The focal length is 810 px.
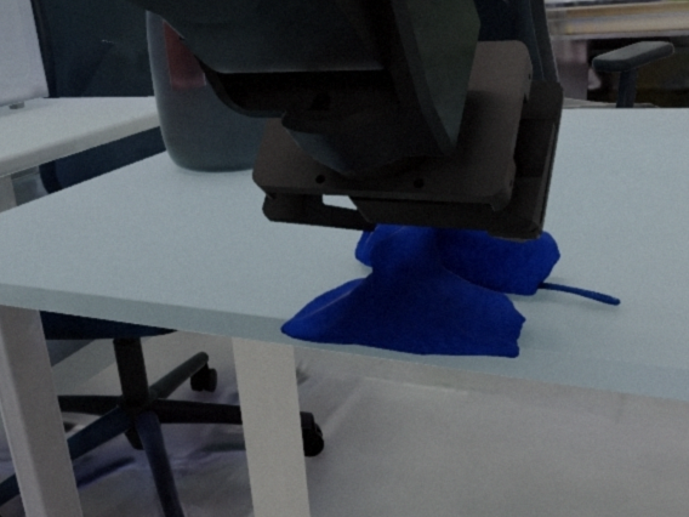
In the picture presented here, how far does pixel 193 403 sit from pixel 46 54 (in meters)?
0.738

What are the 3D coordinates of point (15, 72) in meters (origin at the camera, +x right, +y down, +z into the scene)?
(-0.460, -0.260, 1.115)

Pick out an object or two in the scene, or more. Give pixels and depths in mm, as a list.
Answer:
- blue cloth (427,280): 394 mm
- office chair (140,418): 1506 mm

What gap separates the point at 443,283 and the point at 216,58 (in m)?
0.194

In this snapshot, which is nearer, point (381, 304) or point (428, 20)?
point (428, 20)

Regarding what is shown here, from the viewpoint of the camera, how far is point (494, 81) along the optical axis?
0.992 feet

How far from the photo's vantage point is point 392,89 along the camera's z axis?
25.5 centimetres

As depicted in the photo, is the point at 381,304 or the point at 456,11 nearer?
the point at 456,11

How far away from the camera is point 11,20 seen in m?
1.104

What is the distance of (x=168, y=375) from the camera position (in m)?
1.681

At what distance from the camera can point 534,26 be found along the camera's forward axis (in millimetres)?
1883

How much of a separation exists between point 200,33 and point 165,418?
1386mm

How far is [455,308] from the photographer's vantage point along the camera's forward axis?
14.84 inches

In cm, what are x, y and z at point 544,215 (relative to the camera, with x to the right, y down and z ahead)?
(7.5, -1.6, 30.7)

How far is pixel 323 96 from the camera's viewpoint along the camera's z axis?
0.266 metres

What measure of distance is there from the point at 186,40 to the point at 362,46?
0.177 feet

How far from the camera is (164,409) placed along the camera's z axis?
153.3 cm

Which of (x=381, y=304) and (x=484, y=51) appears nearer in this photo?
(x=484, y=51)
